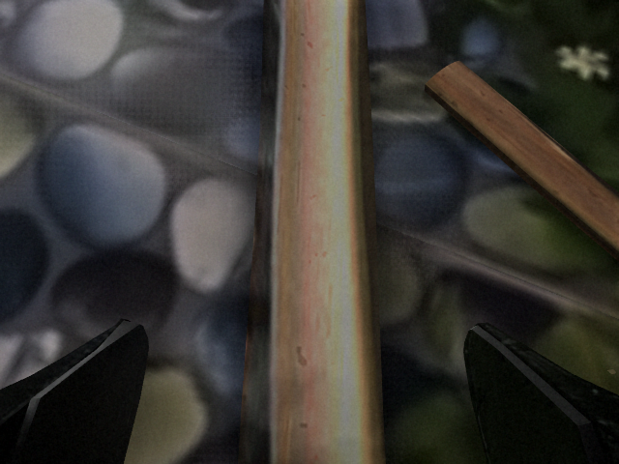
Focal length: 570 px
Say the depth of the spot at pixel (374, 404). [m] 0.163 m
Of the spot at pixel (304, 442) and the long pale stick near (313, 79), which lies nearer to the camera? the spot at pixel (304, 442)
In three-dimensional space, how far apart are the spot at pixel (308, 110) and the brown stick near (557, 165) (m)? 0.089 m
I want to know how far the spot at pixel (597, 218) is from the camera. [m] 0.187 m
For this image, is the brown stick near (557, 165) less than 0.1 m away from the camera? no
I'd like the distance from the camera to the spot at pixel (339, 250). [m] 0.185 m
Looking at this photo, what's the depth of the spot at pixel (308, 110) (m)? 0.206 m
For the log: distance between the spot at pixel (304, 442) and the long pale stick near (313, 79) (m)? 0.127 m
